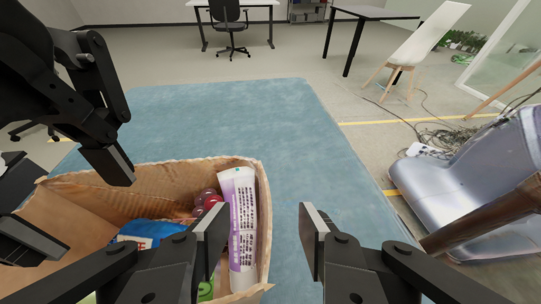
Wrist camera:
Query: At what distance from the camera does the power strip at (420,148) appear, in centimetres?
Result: 146.1
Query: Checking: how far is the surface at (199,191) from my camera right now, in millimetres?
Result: 244
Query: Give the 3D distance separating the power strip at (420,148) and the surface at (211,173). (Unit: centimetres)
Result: 181.3
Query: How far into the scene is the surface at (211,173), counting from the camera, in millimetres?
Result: 224
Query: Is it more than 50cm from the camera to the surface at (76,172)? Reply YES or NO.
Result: NO
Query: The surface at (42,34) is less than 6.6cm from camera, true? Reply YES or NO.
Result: NO
